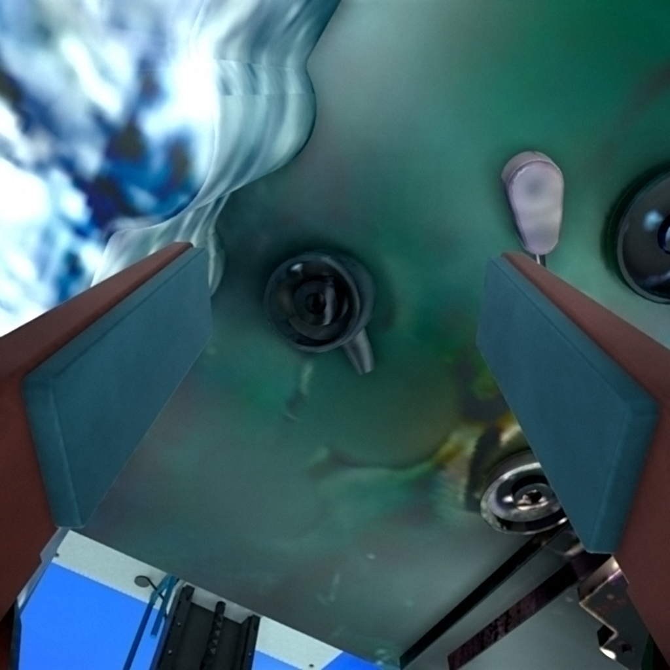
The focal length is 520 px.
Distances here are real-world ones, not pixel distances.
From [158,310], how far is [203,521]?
0.898 feet

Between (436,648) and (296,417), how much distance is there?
0.207 meters

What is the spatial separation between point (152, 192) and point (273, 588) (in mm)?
300

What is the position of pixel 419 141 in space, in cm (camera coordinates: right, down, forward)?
(3.5, -7.9, 21.2)

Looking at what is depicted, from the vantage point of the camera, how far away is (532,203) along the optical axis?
211 millimetres

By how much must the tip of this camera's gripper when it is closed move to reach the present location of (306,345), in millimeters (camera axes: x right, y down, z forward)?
(-15, 15, 126)

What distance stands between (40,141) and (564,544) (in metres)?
0.320

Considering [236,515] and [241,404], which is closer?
[241,404]

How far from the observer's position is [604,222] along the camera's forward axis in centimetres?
22.4

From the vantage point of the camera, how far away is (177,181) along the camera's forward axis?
13.1 centimetres

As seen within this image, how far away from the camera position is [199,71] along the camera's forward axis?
121 millimetres

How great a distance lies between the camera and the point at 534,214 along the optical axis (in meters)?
0.213

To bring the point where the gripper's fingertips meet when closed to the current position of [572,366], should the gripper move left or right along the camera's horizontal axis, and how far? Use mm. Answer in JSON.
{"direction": "right", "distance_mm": 27}

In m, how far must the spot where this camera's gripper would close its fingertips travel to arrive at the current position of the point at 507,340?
0.038

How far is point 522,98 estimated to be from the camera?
20.3 centimetres

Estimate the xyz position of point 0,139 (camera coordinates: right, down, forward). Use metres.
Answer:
(-0.082, -0.048, 0.126)

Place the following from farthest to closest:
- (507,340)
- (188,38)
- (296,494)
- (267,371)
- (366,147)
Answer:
(296,494)
(267,371)
(366,147)
(188,38)
(507,340)

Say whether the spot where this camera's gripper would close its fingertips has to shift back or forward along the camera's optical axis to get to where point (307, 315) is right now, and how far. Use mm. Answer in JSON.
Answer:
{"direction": "forward", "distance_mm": 121}

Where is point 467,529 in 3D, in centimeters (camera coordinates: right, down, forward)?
(8.1, 11.9, 31.5)

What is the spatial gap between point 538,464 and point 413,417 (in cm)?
6.7

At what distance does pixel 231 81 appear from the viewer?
135 millimetres

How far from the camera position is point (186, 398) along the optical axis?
0.277m

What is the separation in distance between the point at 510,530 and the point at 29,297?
262mm

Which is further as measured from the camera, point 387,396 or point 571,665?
point 571,665

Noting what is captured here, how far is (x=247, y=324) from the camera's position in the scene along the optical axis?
0.835 feet

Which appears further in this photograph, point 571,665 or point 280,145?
point 571,665

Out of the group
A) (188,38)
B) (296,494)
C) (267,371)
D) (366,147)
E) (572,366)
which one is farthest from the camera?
(296,494)
